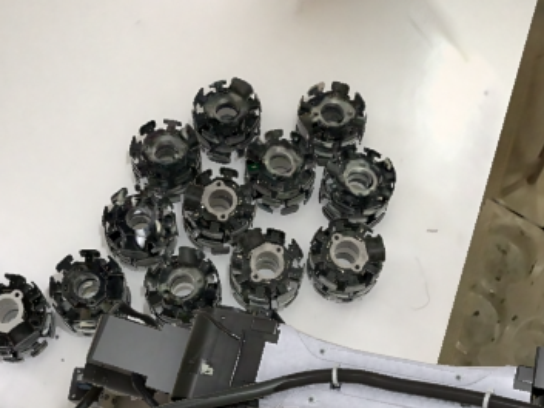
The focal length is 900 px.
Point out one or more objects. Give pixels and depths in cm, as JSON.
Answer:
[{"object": "black stator", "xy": [341, 236], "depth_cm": 103.5}]

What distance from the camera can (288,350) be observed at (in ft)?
2.052

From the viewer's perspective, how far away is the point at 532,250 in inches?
62.67

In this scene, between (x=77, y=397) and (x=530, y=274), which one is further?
(x=530, y=274)

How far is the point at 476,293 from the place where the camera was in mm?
1559

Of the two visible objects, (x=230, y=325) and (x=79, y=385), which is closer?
(x=230, y=325)

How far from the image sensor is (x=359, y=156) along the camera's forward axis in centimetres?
109.8

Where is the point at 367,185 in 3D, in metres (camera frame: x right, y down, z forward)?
(0.115, -0.023, 1.093)

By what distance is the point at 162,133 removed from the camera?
3.548 feet

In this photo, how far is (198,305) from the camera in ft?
3.283

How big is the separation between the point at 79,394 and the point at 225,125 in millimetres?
411

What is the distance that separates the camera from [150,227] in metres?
1.032

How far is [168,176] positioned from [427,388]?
1.834ft

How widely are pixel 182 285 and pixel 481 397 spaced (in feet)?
1.787

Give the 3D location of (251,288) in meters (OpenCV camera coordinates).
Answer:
(-0.023, 0.096, 1.033)

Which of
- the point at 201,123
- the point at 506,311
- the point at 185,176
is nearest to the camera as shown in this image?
the point at 185,176

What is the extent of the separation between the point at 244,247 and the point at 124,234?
0.138m

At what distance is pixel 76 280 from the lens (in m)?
1.010
